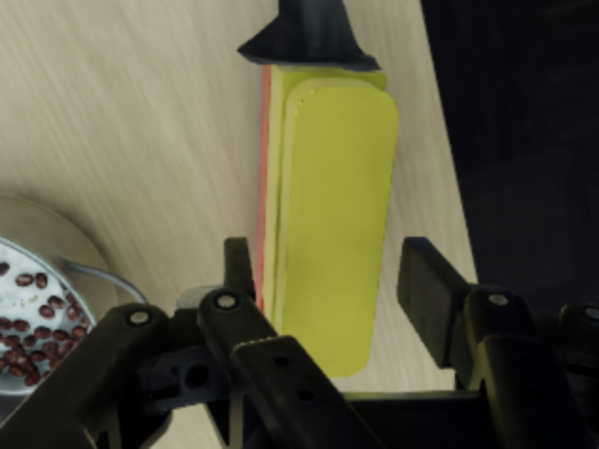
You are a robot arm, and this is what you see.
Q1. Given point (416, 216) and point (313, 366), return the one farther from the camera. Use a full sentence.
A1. Of point (416, 216) and point (313, 366), the more distant from the viewpoint is point (416, 216).

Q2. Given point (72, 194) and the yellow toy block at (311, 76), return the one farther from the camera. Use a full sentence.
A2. Of point (72, 194) and the yellow toy block at (311, 76), the more distant from the viewpoint is point (72, 194).

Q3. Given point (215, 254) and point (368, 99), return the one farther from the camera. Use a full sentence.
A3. Of point (215, 254) and point (368, 99), the more distant from the viewpoint is point (215, 254).

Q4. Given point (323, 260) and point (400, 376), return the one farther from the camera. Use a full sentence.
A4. Of point (323, 260) and point (400, 376), the more distant from the viewpoint is point (400, 376).

